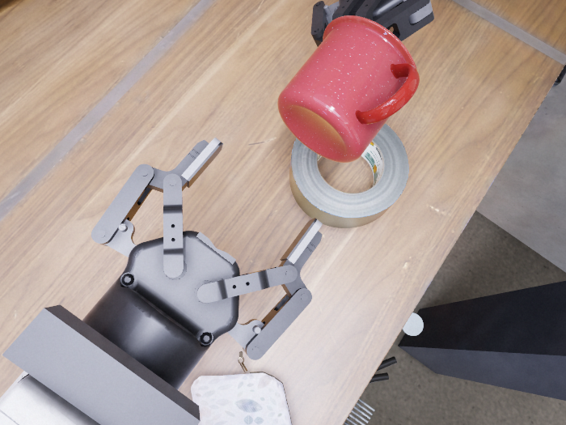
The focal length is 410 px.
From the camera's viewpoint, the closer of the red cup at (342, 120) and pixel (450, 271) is the red cup at (342, 120).
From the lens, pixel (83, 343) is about 194 millimetres away.
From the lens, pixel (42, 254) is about 494 millimetres away.
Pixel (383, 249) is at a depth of 508 millimetres.
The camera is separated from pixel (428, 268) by 503 millimetres.
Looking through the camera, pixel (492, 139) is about 558 millimetres away.
